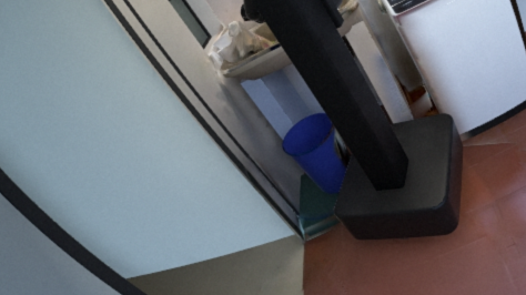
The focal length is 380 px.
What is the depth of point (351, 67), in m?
1.457
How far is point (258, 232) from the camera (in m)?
2.232
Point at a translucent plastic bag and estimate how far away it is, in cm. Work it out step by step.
Location: (236, 50)
Opposite edges: (229, 61), (252, 32)
Apparent size = sqrt((252 - 229)^2 + (61 - 32)^2) = 37 px
Physical size: about 21.7 cm
Depth = focal length * physical size / apparent size = 380 * 21.7 / 37 = 222.9 cm
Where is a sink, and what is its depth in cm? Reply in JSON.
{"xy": [260, 61], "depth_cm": 204.9}
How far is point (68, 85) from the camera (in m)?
1.716
